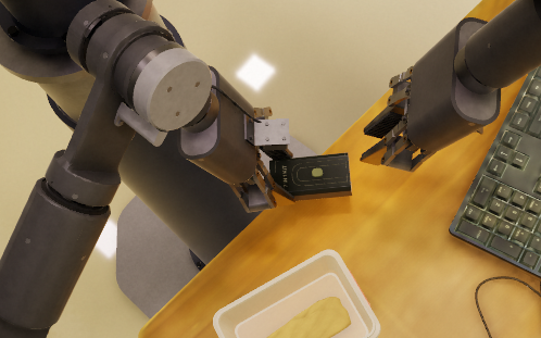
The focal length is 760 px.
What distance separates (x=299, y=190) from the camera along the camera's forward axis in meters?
0.84

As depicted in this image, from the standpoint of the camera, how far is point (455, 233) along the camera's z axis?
84.7cm

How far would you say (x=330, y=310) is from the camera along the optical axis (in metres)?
0.85

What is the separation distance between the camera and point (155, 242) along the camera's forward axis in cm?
164.6

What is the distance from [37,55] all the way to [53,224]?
279 mm

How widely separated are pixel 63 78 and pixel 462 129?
1.297ft

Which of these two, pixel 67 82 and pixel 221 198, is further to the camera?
pixel 221 198

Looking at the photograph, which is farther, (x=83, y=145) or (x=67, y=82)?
(x=67, y=82)

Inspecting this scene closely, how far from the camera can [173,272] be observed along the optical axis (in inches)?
63.61

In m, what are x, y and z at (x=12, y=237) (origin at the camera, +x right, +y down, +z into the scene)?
(-0.191, 0.051, 0.569)

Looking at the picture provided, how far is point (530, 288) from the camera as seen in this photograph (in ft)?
2.69

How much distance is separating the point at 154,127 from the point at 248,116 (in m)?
0.21

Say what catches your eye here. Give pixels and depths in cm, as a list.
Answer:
- yellow cloth (305, 332): 84.1 cm
- clear plastic box (288, 291): 86.5 cm

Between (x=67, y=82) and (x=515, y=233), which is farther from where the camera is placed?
(x=515, y=233)

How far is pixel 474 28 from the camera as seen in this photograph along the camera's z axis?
0.61 metres

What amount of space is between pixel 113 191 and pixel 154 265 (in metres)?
1.09

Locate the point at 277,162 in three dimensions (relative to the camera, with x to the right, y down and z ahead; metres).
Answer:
(0.008, -0.007, 0.860)

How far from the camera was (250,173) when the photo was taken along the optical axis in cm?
73.2
